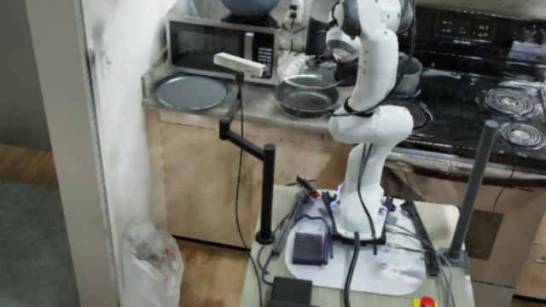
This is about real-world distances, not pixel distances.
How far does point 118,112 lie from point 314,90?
0.82 metres

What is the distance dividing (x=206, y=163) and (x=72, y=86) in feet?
2.65

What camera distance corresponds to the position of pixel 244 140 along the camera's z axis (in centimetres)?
195.4

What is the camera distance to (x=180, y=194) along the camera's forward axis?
2923 millimetres

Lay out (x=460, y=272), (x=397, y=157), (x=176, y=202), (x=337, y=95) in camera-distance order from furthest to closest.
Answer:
1. (x=176, y=202)
2. (x=337, y=95)
3. (x=397, y=157)
4. (x=460, y=272)

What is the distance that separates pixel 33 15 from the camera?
6.548 feet

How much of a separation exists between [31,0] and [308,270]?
3.863 ft

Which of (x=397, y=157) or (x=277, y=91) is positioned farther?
(x=277, y=91)

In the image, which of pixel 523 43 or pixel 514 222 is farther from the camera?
pixel 523 43

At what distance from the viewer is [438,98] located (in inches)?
103.82

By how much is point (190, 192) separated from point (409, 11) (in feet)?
4.68

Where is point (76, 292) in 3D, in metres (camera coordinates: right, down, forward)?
(-0.882, 0.622, 2.899)

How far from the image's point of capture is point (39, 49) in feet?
6.77

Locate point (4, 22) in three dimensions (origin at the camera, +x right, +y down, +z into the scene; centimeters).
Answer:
(-136.8, -66.8, 329.5)

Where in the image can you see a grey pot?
(410, 83)

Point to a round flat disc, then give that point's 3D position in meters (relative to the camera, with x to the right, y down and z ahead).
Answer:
(199,96), at (-0.304, -0.234, 2.660)

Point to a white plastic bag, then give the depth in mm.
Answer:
(143,250), 2698 mm

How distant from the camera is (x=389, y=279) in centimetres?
196.0

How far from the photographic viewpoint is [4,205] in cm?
334.2

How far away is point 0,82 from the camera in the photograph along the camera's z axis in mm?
3523
